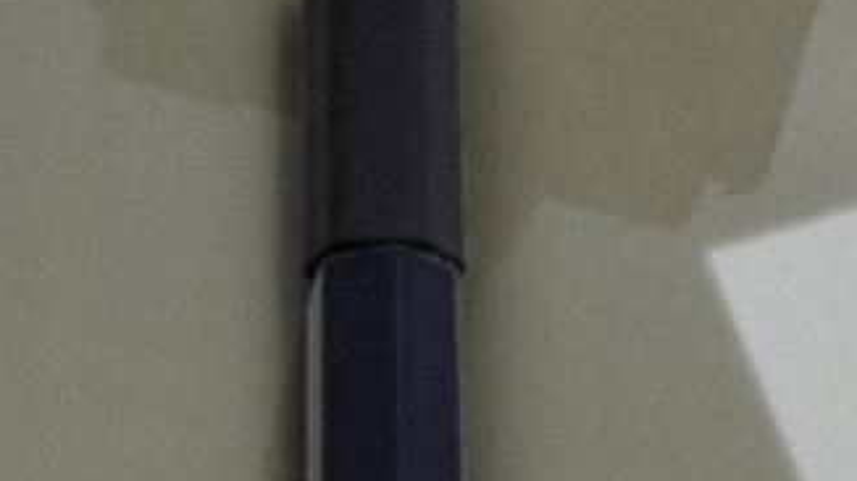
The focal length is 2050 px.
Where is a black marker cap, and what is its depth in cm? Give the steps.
Position in the image: (400, 130)
Edges: (302, 101), (462, 96)
Size in the image = √((462 - 302)² + (101 - 96)²) = 160 px
Real size ≈ 1.1 cm
Depth = focal length × real size / size in the image = 2050 × 1.1 / 160 = 14.1 cm
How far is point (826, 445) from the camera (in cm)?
14.7
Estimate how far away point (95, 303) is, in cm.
14.9
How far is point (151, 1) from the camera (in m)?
0.16
